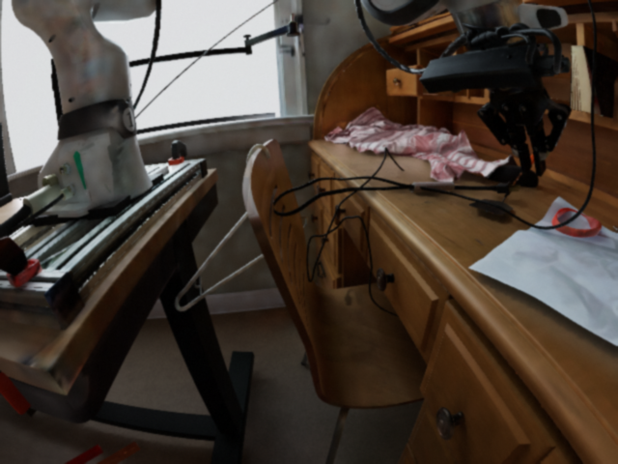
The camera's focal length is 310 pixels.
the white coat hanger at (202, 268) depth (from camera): 0.485 metres
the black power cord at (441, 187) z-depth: 0.441 metres
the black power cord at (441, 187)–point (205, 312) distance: 0.481 metres
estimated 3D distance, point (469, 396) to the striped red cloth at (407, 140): 0.627 metres
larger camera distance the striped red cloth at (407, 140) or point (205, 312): The striped red cloth at (407, 140)
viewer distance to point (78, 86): 0.293 metres
